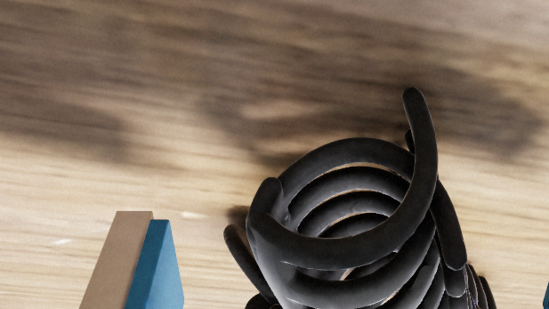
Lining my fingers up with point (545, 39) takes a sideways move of 26 millimetres right.
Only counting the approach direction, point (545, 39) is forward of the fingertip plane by 8 millimetres.
